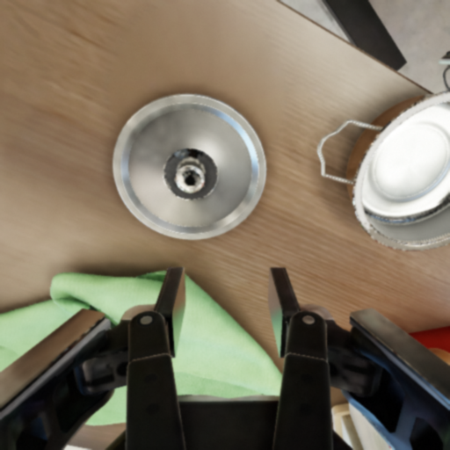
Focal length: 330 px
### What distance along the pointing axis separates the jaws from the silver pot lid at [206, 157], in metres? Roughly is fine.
0.07

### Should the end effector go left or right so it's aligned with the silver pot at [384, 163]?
right

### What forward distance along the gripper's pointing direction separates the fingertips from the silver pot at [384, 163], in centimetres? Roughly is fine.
8

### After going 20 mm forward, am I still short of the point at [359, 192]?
Yes

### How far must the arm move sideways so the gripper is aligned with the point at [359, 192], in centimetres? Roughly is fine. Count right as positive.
8

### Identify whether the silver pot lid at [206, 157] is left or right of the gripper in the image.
left

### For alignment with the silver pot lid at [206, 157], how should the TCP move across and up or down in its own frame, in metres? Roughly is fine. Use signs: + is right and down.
-0.01, -0.05

